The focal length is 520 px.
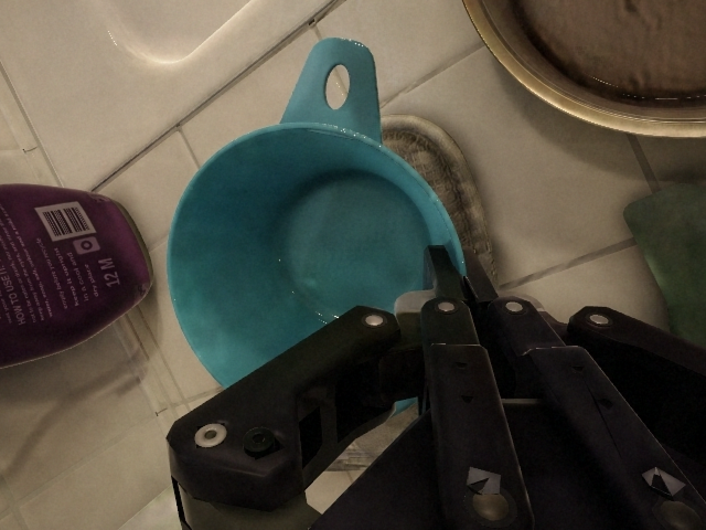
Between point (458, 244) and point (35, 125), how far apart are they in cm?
37.0

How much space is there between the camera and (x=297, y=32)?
0.913ft

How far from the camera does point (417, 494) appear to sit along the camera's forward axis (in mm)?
80

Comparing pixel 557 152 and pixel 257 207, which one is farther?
pixel 557 152

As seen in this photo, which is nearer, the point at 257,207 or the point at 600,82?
the point at 257,207

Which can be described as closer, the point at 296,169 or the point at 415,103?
the point at 296,169

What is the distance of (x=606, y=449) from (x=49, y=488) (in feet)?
1.14

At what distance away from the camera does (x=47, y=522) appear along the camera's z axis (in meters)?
0.31

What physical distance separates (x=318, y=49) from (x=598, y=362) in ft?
0.35

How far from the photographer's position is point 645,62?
0.21 meters

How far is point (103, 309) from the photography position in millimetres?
328

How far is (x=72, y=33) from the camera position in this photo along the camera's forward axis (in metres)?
0.35

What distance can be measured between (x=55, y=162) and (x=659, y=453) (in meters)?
0.42

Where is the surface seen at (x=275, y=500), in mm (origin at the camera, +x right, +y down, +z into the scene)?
(-12, 38, 82)

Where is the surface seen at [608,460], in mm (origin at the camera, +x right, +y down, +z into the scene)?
(38, 29, 78)

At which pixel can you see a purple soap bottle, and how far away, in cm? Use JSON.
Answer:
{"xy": [94, 269], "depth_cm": 32.5}

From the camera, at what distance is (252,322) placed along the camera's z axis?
0.20m

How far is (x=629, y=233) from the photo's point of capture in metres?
0.23
